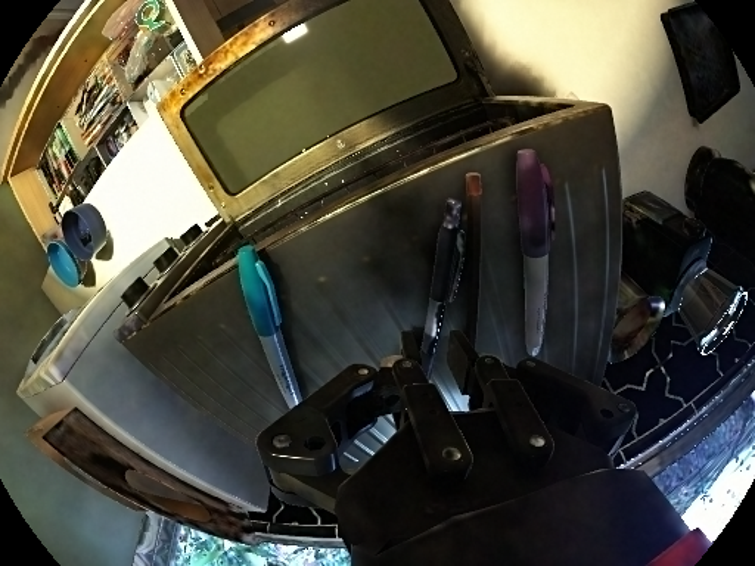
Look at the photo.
Query: Lateral offset direction of the surface at 214,453 relative to the TCP: left or right?
a: right
b: left
Result: b
Query: Would the hand remain short of the surface at 214,453 following a 20 cm forward move along its axis?
a: No
b: Yes
Result: a
Query: Is it an upward or downward move in the gripper's image to point at the surface at 214,453?
a: up
b: down
Result: b
Query: Determine whether the surface at 589,376 or the surface at 192,201 is closer to the gripper's fingertip.
a: the surface at 192,201
b: the surface at 589,376
Result: b
